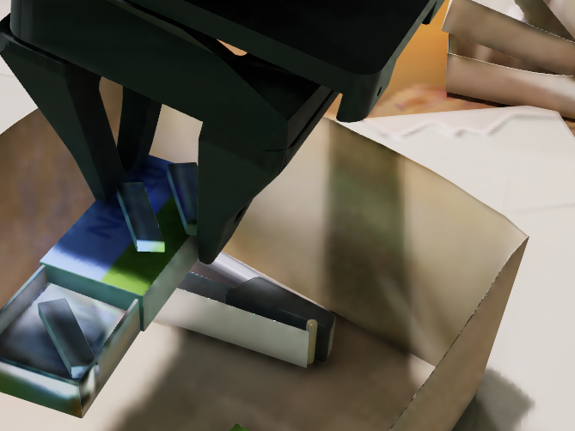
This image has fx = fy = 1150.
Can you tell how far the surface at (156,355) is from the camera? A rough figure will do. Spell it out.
Thirty-nine centimetres
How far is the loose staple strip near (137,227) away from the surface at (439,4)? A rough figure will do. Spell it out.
Ten centimetres
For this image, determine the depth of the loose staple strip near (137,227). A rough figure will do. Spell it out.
Thirty centimetres
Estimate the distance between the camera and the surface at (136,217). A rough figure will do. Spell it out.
Thirty-one centimetres
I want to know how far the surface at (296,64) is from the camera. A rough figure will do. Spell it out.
Twenty-three centimetres
